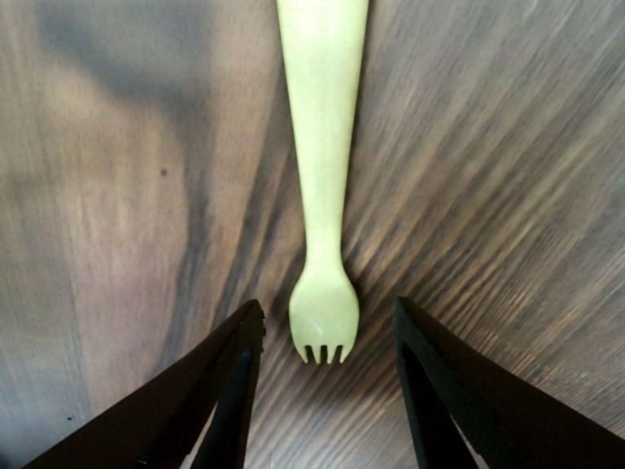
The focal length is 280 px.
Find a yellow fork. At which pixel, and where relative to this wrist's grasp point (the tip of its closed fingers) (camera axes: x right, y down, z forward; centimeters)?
[308, 38], offset (-0.6, -7.0, -3.7)

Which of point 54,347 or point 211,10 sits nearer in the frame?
point 211,10

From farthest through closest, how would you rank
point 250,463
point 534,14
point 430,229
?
point 250,463
point 430,229
point 534,14

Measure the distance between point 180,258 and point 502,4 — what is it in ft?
0.382

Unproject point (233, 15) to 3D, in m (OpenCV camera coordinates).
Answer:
(-0.019, -0.052, 0.066)

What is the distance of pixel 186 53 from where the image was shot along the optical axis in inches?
2.74

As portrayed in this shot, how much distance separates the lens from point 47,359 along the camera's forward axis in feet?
0.424

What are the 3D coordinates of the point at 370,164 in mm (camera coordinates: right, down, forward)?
(17, -21, 83)

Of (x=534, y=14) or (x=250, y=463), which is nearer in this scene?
(x=534, y=14)

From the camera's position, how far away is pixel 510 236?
0.094 meters

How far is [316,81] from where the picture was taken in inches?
2.56

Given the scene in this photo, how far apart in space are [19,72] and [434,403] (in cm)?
14.2

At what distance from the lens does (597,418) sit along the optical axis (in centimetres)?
14.6

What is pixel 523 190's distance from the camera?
0.086 meters

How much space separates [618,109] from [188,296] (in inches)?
5.81

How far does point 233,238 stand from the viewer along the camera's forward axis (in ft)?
0.315

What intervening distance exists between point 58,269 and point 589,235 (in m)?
0.189

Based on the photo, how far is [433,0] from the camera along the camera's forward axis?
6.4 cm
